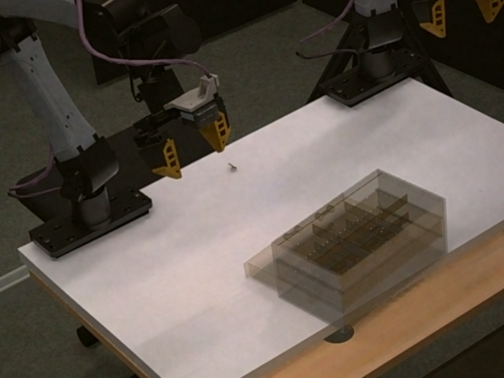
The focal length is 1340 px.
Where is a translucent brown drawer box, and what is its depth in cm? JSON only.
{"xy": [305, 272], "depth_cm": 190.0}
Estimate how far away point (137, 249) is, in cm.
213.4
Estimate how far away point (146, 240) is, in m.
2.152
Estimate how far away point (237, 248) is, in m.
2.101
